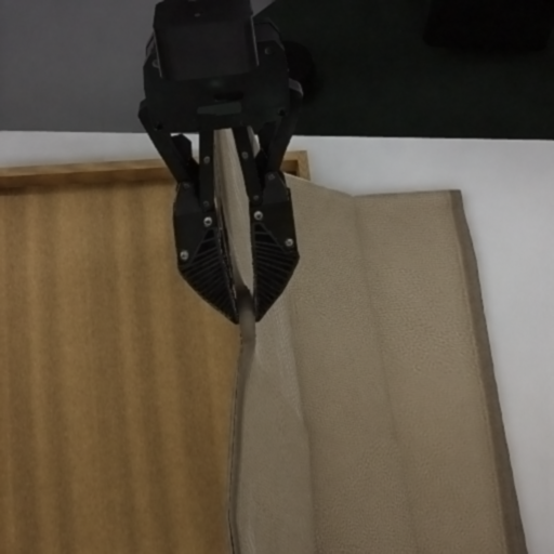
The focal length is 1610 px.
**Question:** Let me know the depth of the wooden tray near (8, 174). In centimetres, please.
**Answer:** 122.9 centimetres

**Question:** How far away from the viewer does the surface at (246, 183) sit? In centimetres, please.
**Answer:** 92.1 centimetres

**Question:** If you measured from the camera, would the surface at (282, 128) or the surface at (255, 7) be closer?
**Answer:** the surface at (282, 128)

